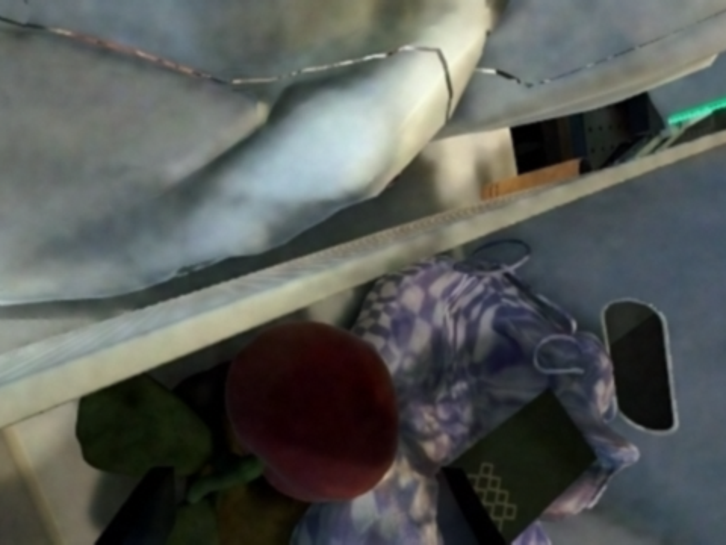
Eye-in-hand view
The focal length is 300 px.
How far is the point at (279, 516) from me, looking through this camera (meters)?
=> 0.157 m
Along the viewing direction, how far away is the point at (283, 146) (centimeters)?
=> 7.4 cm
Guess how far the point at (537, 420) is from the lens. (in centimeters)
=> 19.0 cm
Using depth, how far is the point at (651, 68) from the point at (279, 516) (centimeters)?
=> 21.9 cm
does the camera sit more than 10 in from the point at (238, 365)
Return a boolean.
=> False
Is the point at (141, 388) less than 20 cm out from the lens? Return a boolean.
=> True
